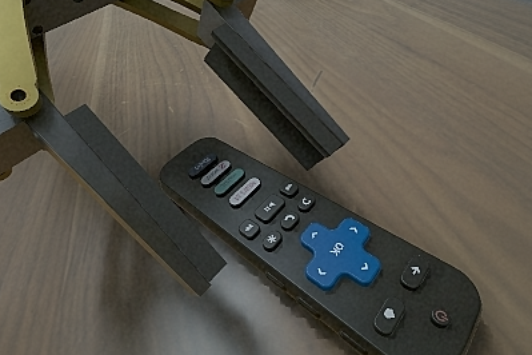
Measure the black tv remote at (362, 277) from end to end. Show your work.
True size ≈ 13.7 cm
Endpoints: (186, 146), (466, 354)
Size in pixels = sqrt((466 - 186)^2 + (354 - 146)^2) = 349 px
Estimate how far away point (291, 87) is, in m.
0.129
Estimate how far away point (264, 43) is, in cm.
13.3
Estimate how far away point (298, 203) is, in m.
0.134
